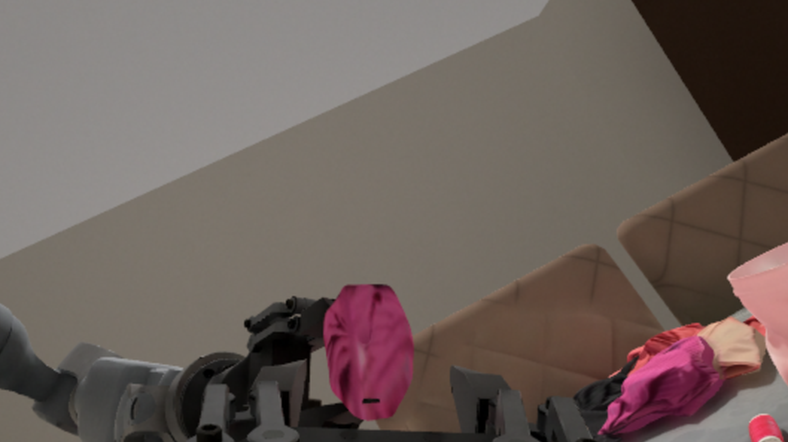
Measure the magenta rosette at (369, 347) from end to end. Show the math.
Real size ≈ 5.9 cm
Edges: (361, 284), (379, 419)
Size in the image = sqrt((379 - 361)^2 + (419 - 284)^2) = 136 px
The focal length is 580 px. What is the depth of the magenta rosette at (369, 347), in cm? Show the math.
Depth = focal length * real size / size in the image = 580 * 5.9 / 136 = 25.2 cm
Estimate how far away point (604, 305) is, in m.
0.861
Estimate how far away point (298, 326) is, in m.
0.304
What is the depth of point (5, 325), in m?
0.643
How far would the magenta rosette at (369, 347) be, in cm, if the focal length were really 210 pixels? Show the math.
Depth = focal length * real size / size in the image = 210 * 5.9 / 136 = 9.1 cm
